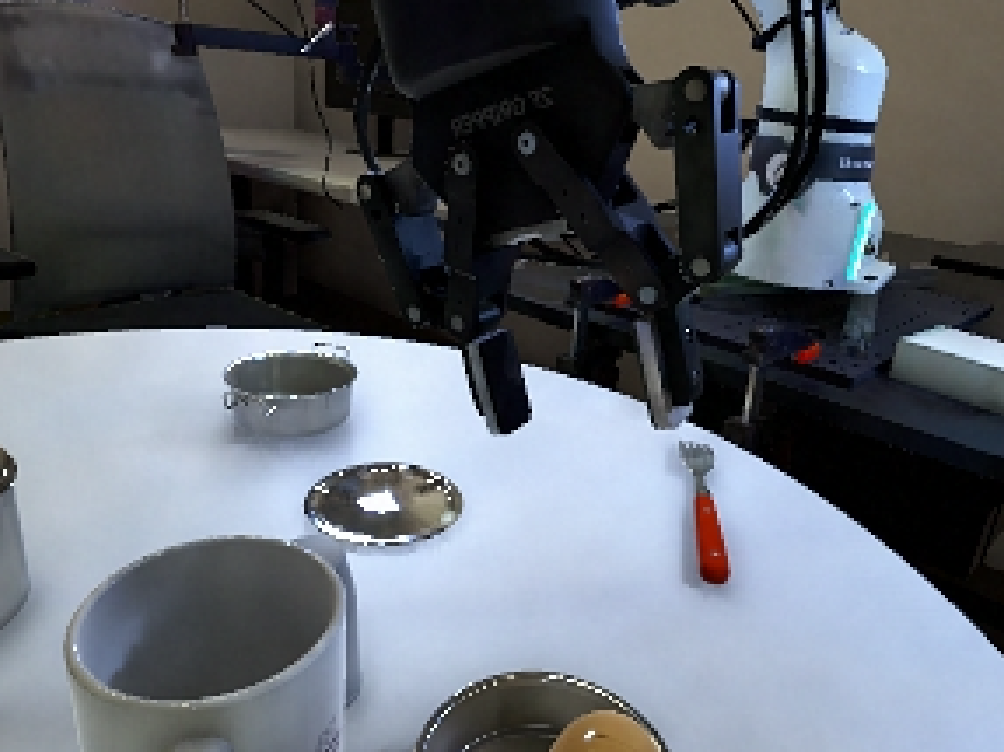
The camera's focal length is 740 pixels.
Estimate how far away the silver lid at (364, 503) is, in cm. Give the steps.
Actual size: about 9.9 cm
Edges: (304, 503), (461, 503)
Size in pixels = 461 - 304 = 157 px
Depth = focal length * actual size / size in pixels = 740 * 9.9 / 157 = 46.7 cm
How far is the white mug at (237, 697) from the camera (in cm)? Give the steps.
Actual size: about 7.8 cm
Edges: (70, 697), (345, 697)
Size in pixels = 345 - 70 = 275 px
Depth = focal length * actual size / size in pixels = 740 * 7.8 / 275 = 21.0 cm
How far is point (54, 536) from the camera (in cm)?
41.9
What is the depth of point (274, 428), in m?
0.543
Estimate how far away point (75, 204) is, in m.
1.380
